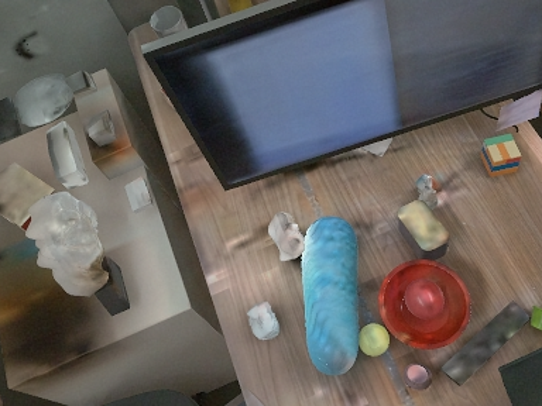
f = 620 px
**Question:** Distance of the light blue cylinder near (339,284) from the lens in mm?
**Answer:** approx. 1100 millimeters

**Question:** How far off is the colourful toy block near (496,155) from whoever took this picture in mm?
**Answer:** approx. 1181 millimeters

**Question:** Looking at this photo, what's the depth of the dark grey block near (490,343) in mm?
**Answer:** approx. 1073 millimeters

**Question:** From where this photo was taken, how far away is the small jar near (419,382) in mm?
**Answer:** approx. 1043 millimeters

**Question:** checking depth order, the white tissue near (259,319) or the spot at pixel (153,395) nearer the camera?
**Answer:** the white tissue near (259,319)

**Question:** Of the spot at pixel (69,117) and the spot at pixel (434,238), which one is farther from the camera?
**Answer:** the spot at pixel (69,117)

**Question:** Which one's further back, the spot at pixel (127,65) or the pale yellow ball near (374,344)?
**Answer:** the spot at pixel (127,65)

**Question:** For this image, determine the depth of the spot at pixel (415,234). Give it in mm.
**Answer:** approx. 1121 millimeters

